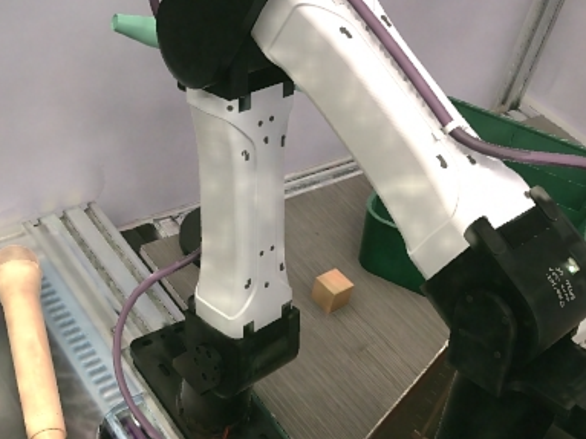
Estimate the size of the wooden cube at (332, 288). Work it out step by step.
Actual size ≈ 3.9 cm
Opposite edges: (319, 304), (344, 277)
Apparent size = sqrt((344 - 319)^2 + (304 - 277)^2) = 37 px
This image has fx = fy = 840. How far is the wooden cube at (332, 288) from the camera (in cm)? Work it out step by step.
Distance from the camera = focal length * actual size / apparent size = 840 * 3.9 / 37 = 88.5 cm
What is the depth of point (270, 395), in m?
0.805
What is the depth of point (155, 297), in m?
0.884
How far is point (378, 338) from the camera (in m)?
0.885
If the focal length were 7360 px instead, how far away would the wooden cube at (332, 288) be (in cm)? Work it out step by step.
Distance from the camera = focal length * actual size / apparent size = 7360 * 3.9 / 37 = 775.8 cm
